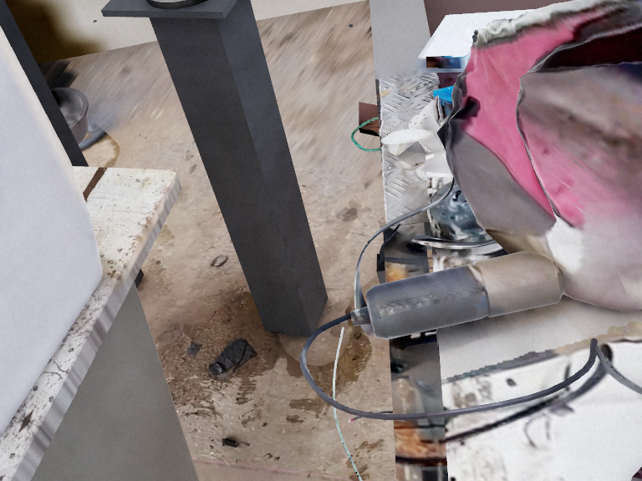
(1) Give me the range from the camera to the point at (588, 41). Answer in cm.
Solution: 60.6
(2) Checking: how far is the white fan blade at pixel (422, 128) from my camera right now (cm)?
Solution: 95.9
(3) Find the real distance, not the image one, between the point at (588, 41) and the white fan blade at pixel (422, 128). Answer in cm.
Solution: 36.3
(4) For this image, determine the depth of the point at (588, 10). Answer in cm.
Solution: 60.9
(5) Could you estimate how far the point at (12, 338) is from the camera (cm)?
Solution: 90.4
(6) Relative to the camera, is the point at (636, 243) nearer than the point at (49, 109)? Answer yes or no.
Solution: Yes
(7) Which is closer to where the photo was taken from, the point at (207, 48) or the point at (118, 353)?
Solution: point at (118, 353)
